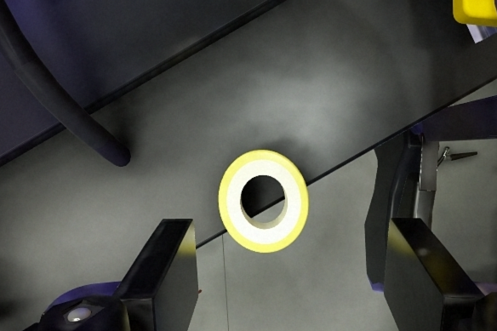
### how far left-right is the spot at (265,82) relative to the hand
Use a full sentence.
The sideways correction needed to align the end effector with the spot at (265,82) is 8 mm left.

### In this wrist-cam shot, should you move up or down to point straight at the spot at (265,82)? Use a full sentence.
In the camera picture, the vertical way to aim at the spot at (265,82) is up.

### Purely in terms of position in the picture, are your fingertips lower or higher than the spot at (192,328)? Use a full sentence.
The fingertips are higher in the picture.

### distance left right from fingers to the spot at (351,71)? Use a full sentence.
To line the gripper up with the spot at (351,71), it needs to move 28 mm right.

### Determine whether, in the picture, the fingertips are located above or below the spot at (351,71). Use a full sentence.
In the picture, the fingertips are below the spot at (351,71).

